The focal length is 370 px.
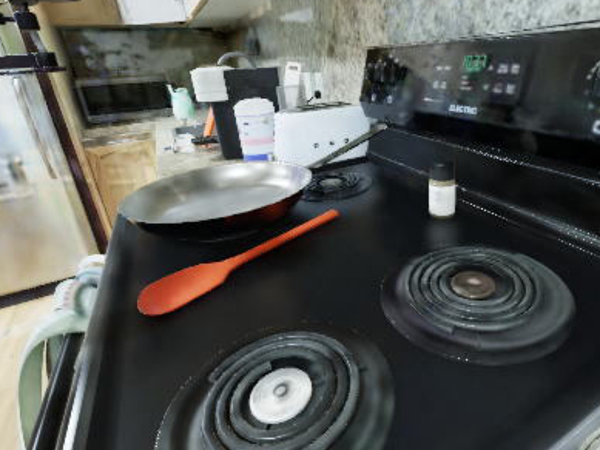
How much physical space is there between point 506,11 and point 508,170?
0.880 feet

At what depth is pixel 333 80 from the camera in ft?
4.034

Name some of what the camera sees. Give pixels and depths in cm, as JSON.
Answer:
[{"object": "silver frying pan", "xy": [201, 208], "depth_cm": 72.8}, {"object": "red spatula", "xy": [190, 287], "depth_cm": 49.9}, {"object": "stove coil", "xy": [457, 308], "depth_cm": 35.6}, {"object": "spice jar", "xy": [440, 170], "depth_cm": 52.8}]

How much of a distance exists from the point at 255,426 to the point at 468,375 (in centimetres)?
17.4

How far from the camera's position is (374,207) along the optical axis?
65.0 centimetres

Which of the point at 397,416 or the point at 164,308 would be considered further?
the point at 164,308

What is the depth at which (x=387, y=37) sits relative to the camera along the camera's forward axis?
0.852 m

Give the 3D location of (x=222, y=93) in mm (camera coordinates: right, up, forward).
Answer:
(-214, 442, 1243)

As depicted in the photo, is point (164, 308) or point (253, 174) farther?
point (253, 174)

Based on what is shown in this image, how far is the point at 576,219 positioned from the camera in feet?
1.353

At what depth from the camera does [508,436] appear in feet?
0.778

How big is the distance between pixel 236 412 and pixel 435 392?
155 mm

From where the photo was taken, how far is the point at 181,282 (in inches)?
19.93

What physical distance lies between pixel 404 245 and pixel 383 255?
3.9 centimetres

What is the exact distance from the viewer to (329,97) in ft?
4.287

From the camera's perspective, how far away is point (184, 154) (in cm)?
151.7

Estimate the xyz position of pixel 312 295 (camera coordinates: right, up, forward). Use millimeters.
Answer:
(27, -77, 448)
